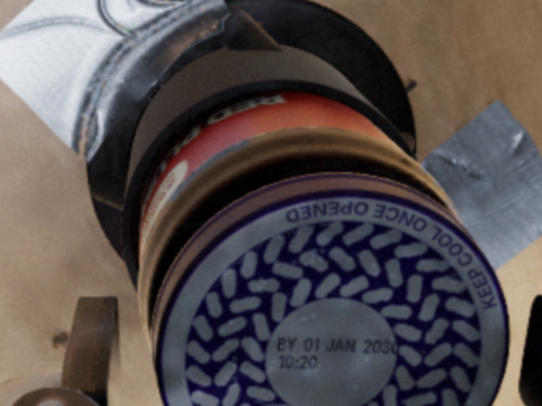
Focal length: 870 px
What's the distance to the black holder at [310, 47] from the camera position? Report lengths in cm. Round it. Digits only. 27
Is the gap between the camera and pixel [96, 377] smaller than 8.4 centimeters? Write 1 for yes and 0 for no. 0
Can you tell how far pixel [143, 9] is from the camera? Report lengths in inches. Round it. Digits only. 11
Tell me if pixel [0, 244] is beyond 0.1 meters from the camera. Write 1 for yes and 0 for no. 1
